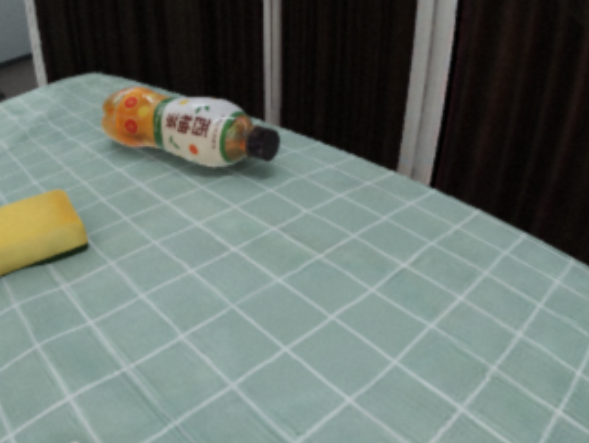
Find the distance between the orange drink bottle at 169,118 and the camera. Around 42.4 centimeters.
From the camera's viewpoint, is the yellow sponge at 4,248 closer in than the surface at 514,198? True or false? True.
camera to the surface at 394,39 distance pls Around 60.8 centimeters.
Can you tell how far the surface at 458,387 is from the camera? Around 23.4 centimeters.
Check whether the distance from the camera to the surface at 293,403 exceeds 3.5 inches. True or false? True.
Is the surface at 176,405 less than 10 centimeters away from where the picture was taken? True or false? False.
